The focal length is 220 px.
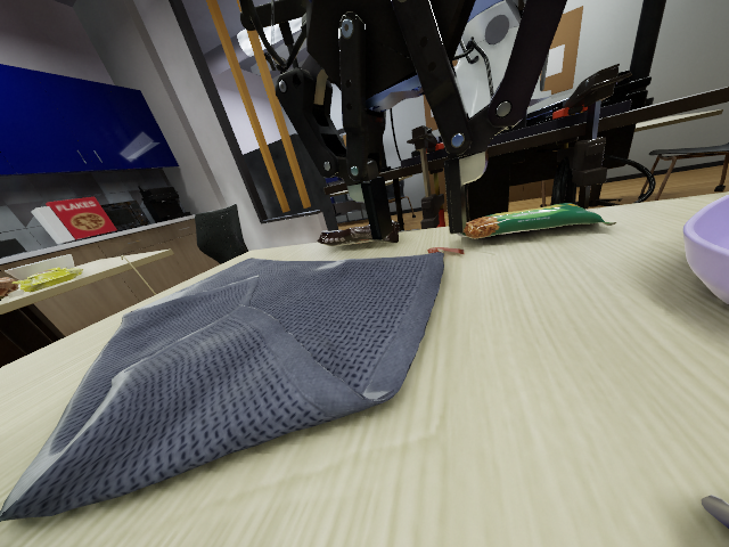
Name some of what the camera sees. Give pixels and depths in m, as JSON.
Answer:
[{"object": "green snack package", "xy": [565, 215], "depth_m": 0.193}, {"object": "dark gray towel", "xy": [187, 368], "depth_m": 0.135}, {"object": "yellow snack packet", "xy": [38, 284], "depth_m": 0.757}, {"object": "chair", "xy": [235, 238], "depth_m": 1.359}]

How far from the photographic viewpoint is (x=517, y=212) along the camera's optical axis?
210 millimetres

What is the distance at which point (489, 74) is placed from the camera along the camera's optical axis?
1.088 feet

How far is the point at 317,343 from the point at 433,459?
81mm

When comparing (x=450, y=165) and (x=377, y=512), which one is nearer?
(x=377, y=512)

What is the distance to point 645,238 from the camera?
16.7 cm

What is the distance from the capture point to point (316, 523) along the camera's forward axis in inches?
2.55

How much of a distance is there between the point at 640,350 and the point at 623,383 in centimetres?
2.3

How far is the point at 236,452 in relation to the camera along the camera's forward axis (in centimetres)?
8.8

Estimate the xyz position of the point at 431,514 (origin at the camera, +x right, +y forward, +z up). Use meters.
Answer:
(0.019, 0.061, -0.068)

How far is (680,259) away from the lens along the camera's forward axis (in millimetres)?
136

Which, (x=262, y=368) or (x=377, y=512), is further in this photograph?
(x=262, y=368)

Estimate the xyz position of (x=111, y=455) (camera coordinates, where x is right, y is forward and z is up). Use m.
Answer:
(-0.107, 0.092, -0.077)

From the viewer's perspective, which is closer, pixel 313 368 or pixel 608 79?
pixel 313 368

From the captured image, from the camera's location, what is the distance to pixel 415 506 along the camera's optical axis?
0.208 feet

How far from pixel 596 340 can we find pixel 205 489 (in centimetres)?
17.1

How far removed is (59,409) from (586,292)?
1.086 ft

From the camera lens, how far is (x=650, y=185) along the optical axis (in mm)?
268
